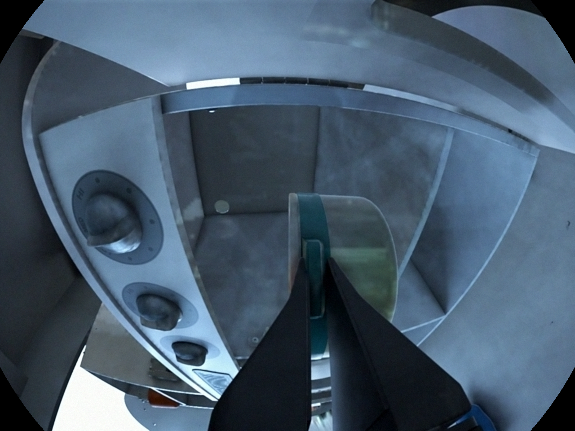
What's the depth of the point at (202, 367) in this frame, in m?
0.206
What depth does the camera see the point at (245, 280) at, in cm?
30.4
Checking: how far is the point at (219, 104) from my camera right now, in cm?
7.9
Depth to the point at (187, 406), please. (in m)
0.457
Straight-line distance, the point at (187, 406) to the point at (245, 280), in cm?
56.8
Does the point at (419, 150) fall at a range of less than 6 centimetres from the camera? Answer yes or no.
No
